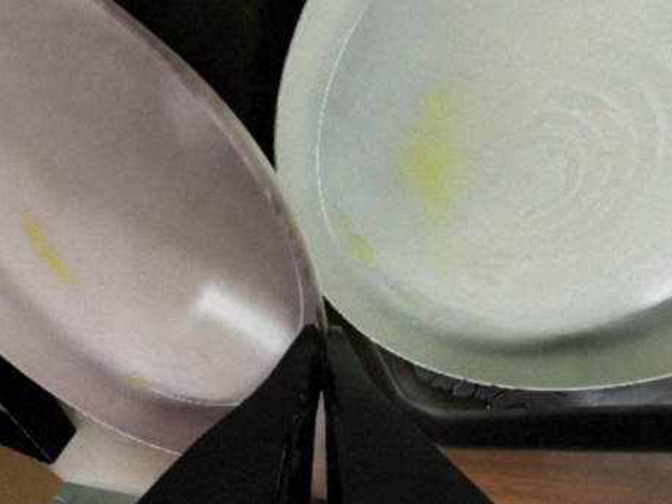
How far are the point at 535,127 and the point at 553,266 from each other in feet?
0.185

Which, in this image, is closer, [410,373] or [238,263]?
[238,263]

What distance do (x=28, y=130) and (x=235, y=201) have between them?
0.242 feet

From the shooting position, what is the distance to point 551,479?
0.214 meters

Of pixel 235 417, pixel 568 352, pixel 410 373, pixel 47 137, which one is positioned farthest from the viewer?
pixel 410 373

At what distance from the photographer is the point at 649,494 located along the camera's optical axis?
7.72 inches

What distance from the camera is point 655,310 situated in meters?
0.137

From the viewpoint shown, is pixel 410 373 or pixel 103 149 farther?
pixel 410 373

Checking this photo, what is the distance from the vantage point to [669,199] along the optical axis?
11.9 centimetres

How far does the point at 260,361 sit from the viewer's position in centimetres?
13.0

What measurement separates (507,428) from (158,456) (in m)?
0.419

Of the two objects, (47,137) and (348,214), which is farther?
(348,214)

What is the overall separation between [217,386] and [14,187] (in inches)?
4.32

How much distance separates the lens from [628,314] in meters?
0.141

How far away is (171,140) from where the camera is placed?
96mm

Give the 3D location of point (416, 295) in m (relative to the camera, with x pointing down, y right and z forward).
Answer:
(0.023, 0.039, 0.166)

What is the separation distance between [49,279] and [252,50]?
13.1 cm

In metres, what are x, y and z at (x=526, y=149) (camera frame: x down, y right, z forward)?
(-0.034, 0.067, 0.124)

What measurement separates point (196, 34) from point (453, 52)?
94mm

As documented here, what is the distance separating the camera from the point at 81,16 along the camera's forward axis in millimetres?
86

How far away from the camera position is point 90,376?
0.169 meters

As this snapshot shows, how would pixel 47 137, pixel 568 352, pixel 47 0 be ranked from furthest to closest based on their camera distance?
pixel 568 352 → pixel 47 137 → pixel 47 0

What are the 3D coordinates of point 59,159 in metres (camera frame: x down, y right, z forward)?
(-0.029, -0.090, 0.112)
